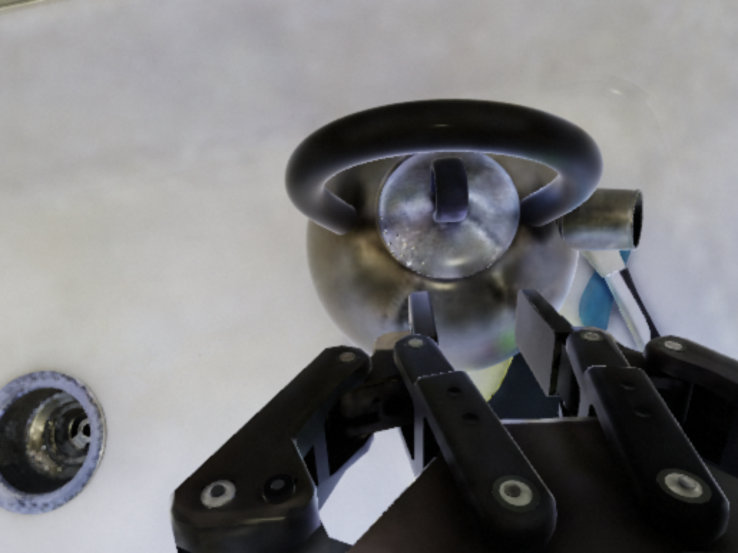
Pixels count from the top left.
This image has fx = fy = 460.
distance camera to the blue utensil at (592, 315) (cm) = 35.2
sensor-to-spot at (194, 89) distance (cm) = 33.6
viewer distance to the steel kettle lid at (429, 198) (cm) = 24.0
